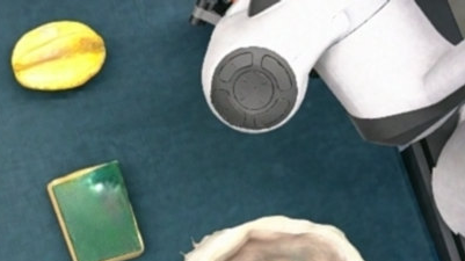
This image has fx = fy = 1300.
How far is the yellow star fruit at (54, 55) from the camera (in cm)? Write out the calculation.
Physical size: about 9.7 cm
Edges: (11, 60), (105, 51)
Apparent size = sqrt((105 - 11)^2 + (60 - 51)^2) = 94 px
Depth = focal length * physical size / apparent size = 1300 * 9.7 / 94 = 134.1 cm
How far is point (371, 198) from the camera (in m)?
1.37
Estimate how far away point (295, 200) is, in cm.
135.7
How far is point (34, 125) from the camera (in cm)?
133.3
